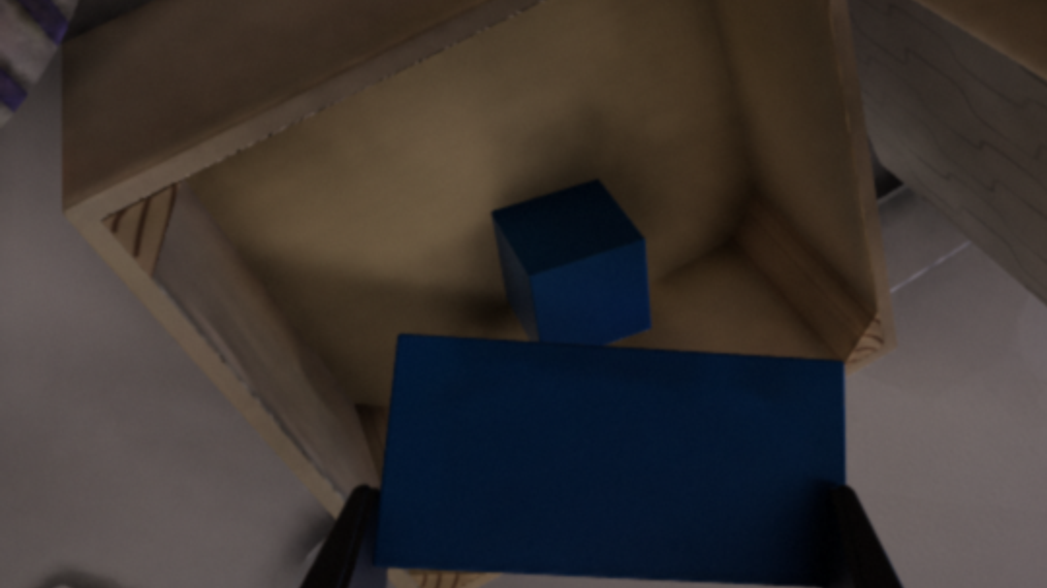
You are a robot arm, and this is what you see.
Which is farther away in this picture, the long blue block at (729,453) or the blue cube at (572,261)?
Looks like the blue cube.
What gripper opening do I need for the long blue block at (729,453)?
Best guess: 1.1 inches.
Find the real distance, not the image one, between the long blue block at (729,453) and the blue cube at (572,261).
Roughly 4.2 inches in a straight line.
